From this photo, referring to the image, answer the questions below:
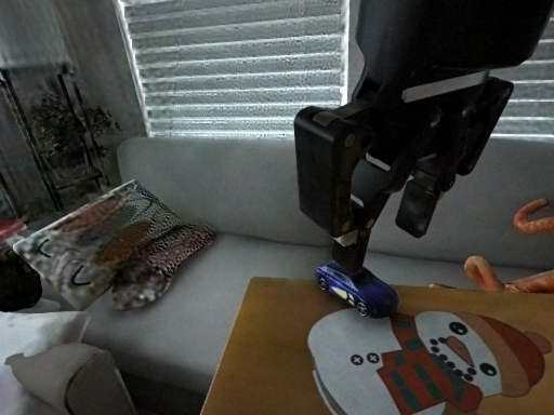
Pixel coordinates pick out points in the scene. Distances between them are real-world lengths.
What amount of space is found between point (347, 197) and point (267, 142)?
1.094 meters

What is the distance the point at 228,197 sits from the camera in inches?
49.41

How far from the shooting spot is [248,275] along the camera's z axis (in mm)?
1111

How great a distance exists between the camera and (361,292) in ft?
0.802

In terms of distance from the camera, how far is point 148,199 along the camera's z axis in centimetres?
124.9

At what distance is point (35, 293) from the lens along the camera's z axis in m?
0.975

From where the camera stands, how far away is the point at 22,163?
151.8 cm

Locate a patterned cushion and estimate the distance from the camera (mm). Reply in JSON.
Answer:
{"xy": [127, 214], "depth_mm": 1157}

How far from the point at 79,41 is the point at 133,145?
513mm

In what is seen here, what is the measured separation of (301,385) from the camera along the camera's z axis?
0.672 ft

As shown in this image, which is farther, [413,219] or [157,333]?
[157,333]

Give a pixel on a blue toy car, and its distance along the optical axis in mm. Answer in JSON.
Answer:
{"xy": [378, 292], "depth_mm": 245}

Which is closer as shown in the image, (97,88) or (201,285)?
(201,285)

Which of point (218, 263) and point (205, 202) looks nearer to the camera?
point (218, 263)

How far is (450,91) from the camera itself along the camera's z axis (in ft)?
0.510

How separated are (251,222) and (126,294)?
0.487 meters

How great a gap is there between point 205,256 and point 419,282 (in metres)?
0.723

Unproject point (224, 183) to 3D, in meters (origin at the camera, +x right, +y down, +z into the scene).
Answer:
(-0.195, -0.090, 1.247)

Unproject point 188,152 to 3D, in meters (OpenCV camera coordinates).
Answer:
(-0.338, -0.209, 1.288)

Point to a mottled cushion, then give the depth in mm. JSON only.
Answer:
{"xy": [129, 276], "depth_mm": 1029}
